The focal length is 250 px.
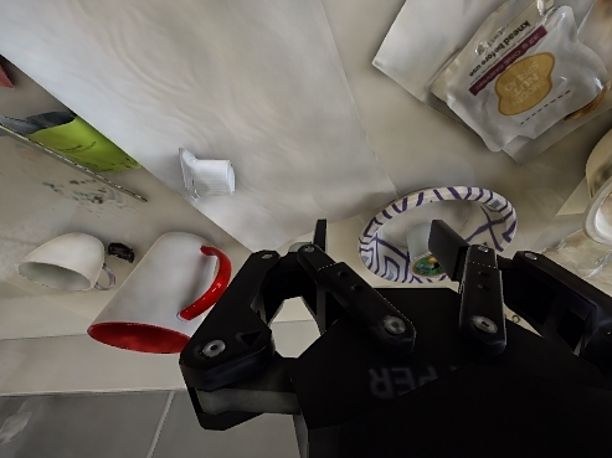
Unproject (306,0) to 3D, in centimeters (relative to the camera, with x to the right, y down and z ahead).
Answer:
(0.2, -12.9, 13.3)

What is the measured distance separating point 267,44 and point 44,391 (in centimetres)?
73.5

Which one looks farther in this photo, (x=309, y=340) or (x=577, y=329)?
(x=309, y=340)

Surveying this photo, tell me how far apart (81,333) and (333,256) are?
60.6cm

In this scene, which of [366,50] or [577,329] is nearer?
[577,329]

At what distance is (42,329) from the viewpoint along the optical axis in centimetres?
59.9

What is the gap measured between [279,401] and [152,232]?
11.81 inches

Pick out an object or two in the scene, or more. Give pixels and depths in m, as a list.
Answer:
- wooden stirrer (14, 135): 0.192 m
- white packet (500, 81): 0.139 m
- lime green wrapper (104, 152): 0.212 m
- tipped white creamer cup (210, 174): 0.201 m

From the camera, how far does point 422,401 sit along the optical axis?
3.7 centimetres

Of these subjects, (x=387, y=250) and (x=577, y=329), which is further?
(x=387, y=250)

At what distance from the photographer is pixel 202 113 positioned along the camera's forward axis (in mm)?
192

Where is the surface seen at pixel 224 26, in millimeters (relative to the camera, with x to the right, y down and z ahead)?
(-46, -122, 149)

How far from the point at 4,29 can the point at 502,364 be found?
0.28m

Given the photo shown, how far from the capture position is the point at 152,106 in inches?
7.44

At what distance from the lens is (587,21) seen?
0.388 feet

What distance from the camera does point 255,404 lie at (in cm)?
7.2

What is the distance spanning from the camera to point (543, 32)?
0.12 meters

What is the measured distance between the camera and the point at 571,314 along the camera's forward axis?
0.08 metres
